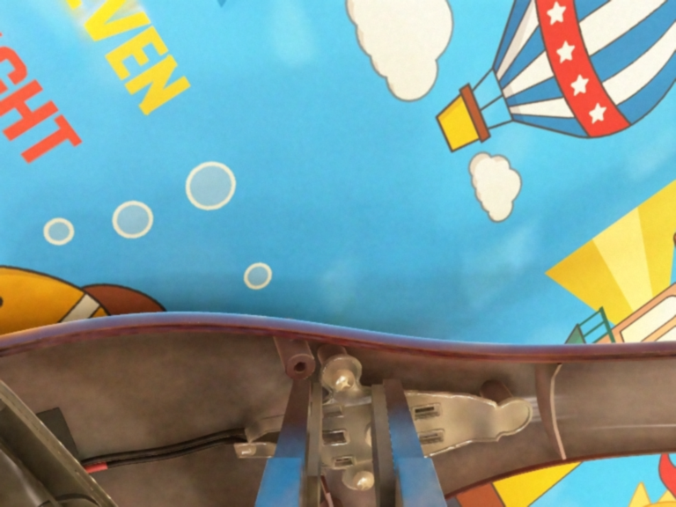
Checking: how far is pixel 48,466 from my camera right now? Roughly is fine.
approx. 0.16 m

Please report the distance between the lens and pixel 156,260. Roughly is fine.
approx. 0.20 m

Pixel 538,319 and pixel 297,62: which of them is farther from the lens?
pixel 538,319

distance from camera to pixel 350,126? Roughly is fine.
approx. 0.21 m

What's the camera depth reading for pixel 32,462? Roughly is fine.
approx. 0.16 m

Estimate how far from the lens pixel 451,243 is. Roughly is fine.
approx. 0.24 m

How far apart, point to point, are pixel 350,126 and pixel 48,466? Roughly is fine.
approx. 0.11 m

